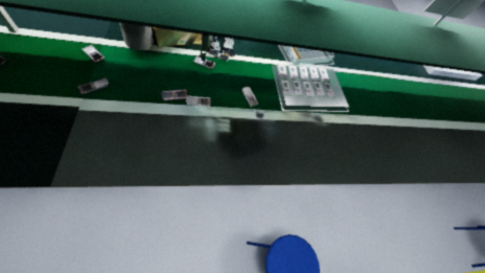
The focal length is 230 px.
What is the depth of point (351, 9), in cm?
129.1
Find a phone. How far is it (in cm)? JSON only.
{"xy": [86, 87], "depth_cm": 121.6}
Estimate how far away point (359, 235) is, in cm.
190.9
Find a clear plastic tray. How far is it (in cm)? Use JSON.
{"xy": [285, 106], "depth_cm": 143.7}
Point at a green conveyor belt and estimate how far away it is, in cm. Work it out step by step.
Location: (129, 66)
Edge pixels: (93, 72), (275, 83)
Size in pixels = √((275 - 93)² + (83 - 72)²) = 182 px
Real size ≈ 109.0 cm
Distance from the camera = focal length · real size / size in pixels = 230 · 109.0 / 182 = 137.7 cm
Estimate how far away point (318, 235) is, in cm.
183.3
